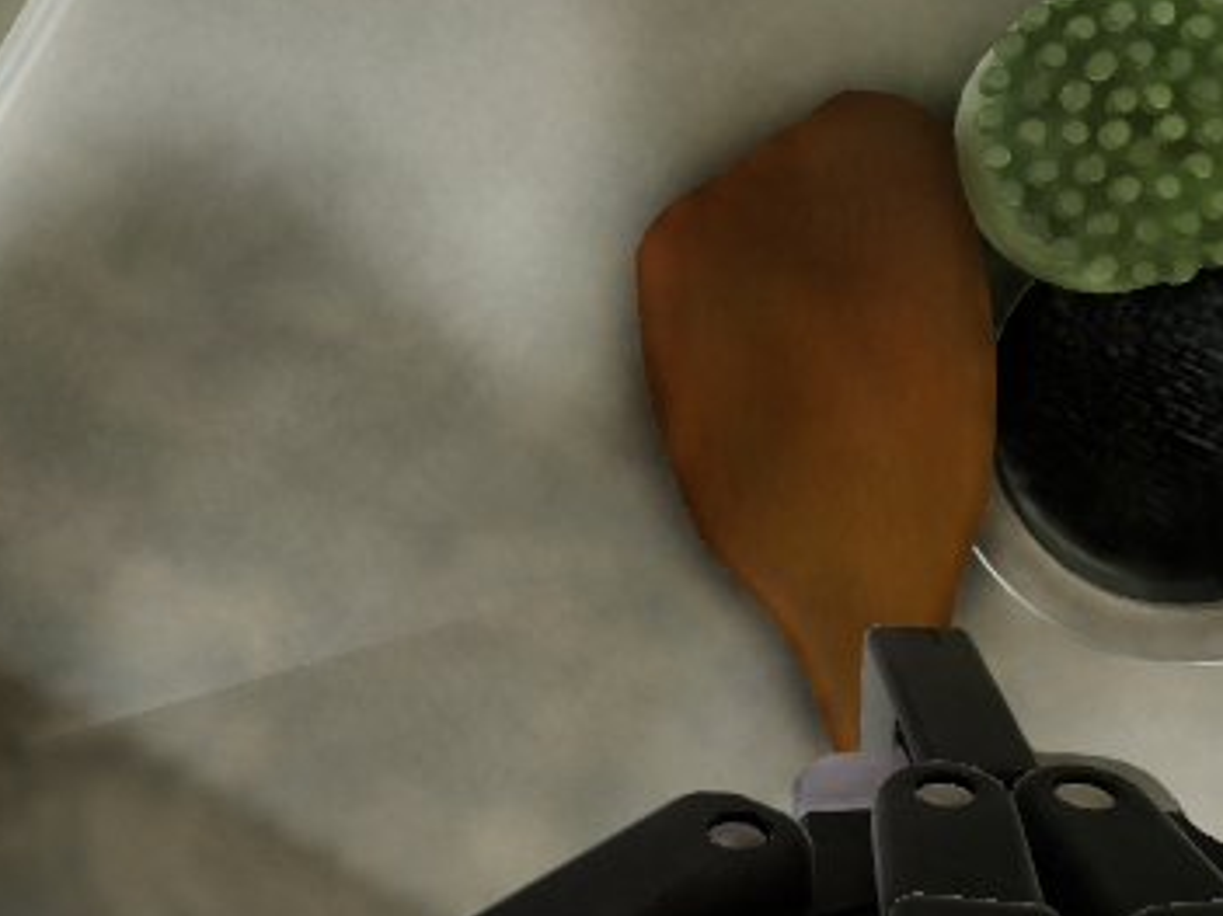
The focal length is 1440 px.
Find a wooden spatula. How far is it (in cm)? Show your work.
Position in the image: (872, 325)
Edges: (665, 452), (996, 397)
Span in pixels = √((996 − 665)² + (452 − 397)²) = 336 px
Actual span ≈ 7.1 cm
Distance from the camera = focal length × actual span / span in pixels = 1440 × 7.1 / 336 = 30.4 cm
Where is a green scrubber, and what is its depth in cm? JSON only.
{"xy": [1179, 154], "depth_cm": 28.5}
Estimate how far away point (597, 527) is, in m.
0.313
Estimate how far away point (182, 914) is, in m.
0.306
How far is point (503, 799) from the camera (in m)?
0.308
